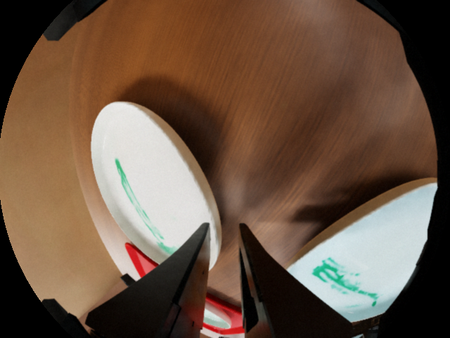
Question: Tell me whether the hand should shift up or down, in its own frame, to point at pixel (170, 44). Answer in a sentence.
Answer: It's up in the gripper's frame.

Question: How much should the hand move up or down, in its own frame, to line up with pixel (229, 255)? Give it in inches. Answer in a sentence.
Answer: Shift 2.0 inches down.

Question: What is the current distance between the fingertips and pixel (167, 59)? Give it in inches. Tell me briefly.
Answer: Approximately 4.9 inches.

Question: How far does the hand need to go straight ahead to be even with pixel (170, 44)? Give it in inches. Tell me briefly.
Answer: Roughly 1.6 inches.

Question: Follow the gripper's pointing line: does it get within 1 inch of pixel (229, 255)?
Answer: No

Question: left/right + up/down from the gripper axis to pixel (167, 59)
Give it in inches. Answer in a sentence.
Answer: You'd move 1.6 inches left and 4.3 inches up.

